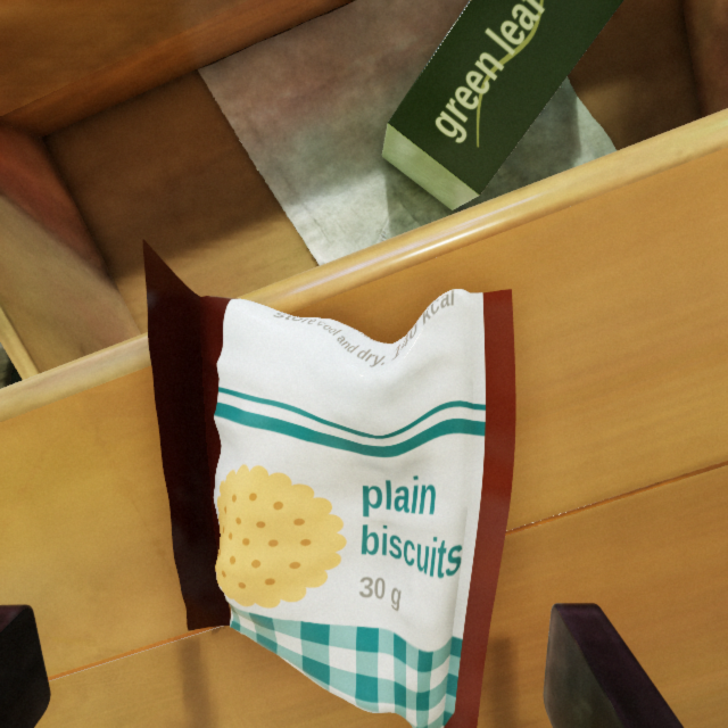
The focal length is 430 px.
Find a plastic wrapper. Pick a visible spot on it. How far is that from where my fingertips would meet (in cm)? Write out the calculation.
Where the fingertips would meet: at (305, 592), depth ~ 8.6 cm
Plastic wrapper: at (358, 466), depth ~ 9.0 cm
Forward = object depth - fingertip depth = 9.0 - 8.6 = 0.4 cm
Right of the fingertips ~ 1.1 cm
Down from the fingertips ~ -2.4 cm
Straight-line distance = sqrt(forward**2 + right**2 + down**2) = sqrt(0.4**2 + 1.1**2 + (-2.4)**2) = 2.7 cm
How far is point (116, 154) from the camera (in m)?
0.327
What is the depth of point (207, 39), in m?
0.285
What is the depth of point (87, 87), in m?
0.287
